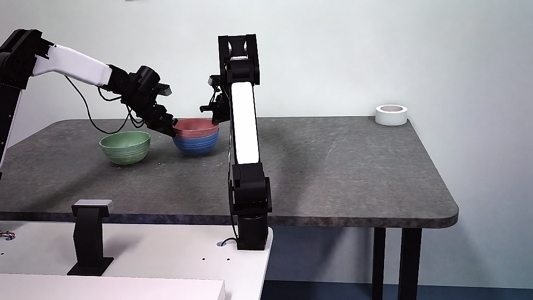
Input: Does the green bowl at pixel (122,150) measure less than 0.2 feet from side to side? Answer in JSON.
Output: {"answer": false}
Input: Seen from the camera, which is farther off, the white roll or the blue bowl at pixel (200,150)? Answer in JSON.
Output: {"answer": "white roll"}
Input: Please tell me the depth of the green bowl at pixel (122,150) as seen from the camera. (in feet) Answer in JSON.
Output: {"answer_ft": 4.3}
